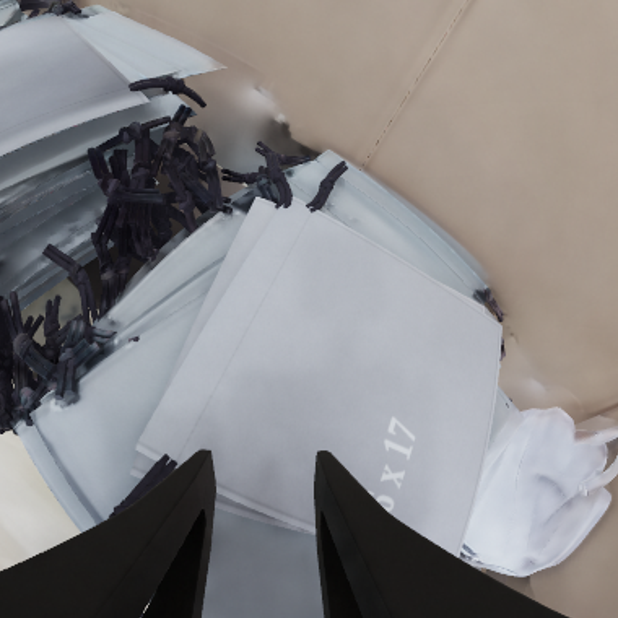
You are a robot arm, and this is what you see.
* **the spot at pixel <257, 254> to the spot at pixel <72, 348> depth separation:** 47 mm
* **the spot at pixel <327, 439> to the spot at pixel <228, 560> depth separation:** 32 mm
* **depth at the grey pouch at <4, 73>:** 112 mm
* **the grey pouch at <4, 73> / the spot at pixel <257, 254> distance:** 186 mm
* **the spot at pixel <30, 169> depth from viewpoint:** 124 mm
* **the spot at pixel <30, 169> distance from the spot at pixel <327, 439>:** 191 mm
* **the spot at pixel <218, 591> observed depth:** 111 mm
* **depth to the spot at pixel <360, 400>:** 163 mm
